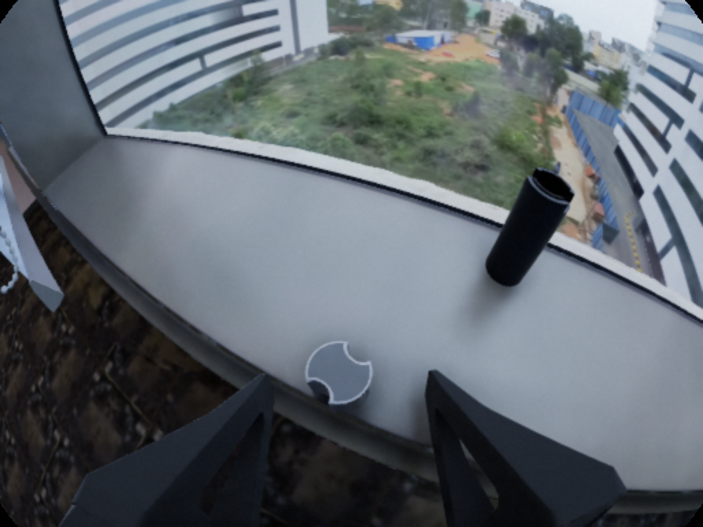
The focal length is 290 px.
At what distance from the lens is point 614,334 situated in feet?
0.388

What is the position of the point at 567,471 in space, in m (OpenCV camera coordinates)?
(0.040, 0.039, 0.034)

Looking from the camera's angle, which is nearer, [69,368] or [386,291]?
[386,291]

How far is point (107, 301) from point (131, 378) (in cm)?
57.7

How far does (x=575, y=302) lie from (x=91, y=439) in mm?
1803

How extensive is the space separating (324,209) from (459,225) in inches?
3.26

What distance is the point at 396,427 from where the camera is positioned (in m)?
0.104

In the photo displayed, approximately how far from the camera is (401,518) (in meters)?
0.772

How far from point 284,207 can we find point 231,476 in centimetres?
15.0

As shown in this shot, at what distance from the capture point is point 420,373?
0.117 meters

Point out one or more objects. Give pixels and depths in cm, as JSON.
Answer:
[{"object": "grey notched cylinder", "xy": [330, 365], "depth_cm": 9.8}]

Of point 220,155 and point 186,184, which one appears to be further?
point 220,155

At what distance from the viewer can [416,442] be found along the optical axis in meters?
0.100

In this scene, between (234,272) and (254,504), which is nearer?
(254,504)

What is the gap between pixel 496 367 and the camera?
4.57 inches

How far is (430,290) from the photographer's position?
0.142 metres

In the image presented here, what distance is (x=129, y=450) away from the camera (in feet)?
2.827

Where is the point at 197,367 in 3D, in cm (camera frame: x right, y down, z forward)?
(-69.5, 46.6, 113.7)
